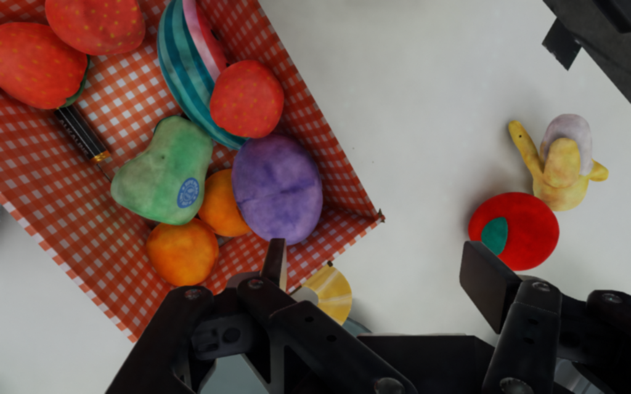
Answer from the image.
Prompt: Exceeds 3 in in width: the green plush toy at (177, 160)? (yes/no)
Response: no

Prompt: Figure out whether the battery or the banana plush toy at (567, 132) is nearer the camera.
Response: the battery

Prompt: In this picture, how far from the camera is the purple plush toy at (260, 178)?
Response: 9.9 in

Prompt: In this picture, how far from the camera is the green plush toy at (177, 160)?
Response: 10.3 in

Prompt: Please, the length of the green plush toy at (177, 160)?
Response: 3.0 in

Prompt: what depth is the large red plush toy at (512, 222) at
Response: 14.0 in

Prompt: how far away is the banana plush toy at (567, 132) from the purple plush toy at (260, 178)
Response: 11.7 in

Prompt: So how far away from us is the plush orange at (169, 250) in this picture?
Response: 10.7 in

